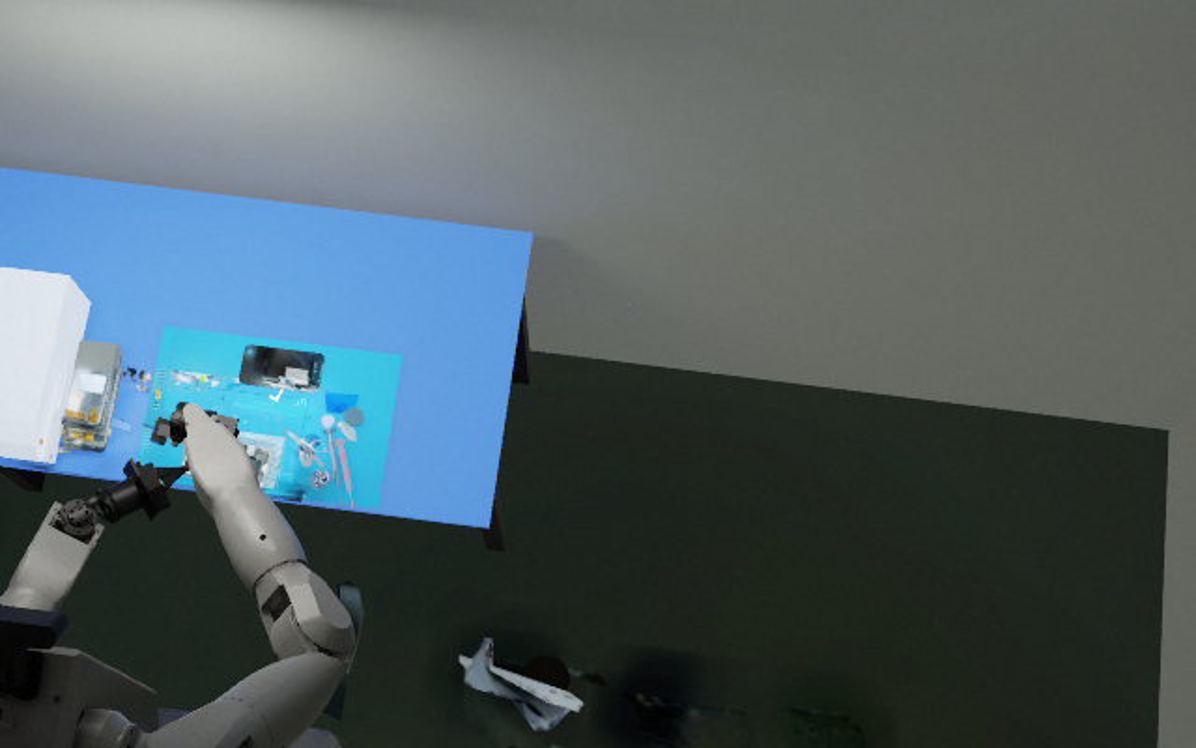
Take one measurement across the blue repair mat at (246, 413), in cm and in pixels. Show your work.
Physical size ≈ 42.8 cm
Opposite edges: (149, 401), (390, 432)
Size in pixels = √((390 - 149)² + (432 - 401)²) = 243 px
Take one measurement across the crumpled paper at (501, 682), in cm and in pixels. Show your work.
Physical size ≈ 21.4 cm
Opposite edges: (472, 656), (552, 729)
Size in pixels = √((552 - 472)² + (729 - 656)²) = 108 px
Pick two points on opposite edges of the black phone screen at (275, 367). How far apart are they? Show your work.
Physical size ≈ 14.7 cm
Opposite edges: (241, 363), (323, 373)
Size in pixels = √((323 - 241)² + (373 - 363)²) = 83 px
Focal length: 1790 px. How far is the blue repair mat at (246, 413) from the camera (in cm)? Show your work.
Distance from the camera = focal length × physical size / size in pixels = 1790 × 42.8 / 243 = 315.3 cm
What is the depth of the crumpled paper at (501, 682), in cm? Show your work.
Distance from the camera = focal length × physical size / size in pixels = 1790 × 21.4 / 108 = 354.7 cm
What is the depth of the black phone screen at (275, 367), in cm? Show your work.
Distance from the camera = focal length × physical size / size in pixels = 1790 × 14.7 / 83 = 317.0 cm
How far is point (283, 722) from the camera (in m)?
2.457
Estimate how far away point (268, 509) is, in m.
2.783
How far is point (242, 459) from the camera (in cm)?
282.5
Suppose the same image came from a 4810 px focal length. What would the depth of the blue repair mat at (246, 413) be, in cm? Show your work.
Distance from the camera = focal length × physical size / size in pixels = 4810 × 42.8 / 243 = 847.2 cm
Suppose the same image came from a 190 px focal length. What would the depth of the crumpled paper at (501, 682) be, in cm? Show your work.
Distance from the camera = focal length × physical size / size in pixels = 190 × 21.4 / 108 = 37.6 cm
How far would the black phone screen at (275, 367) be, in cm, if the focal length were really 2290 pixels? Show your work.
Distance from the camera = focal length × physical size / size in pixels = 2290 × 14.7 / 83 = 405.6 cm
